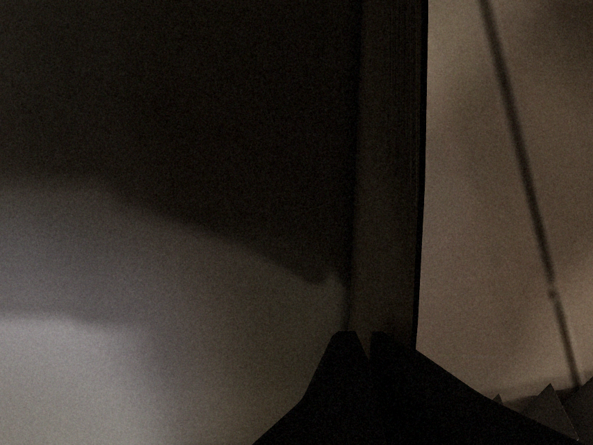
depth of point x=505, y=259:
287 millimeters
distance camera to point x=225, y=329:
134 millimeters
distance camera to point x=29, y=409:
141 millimeters
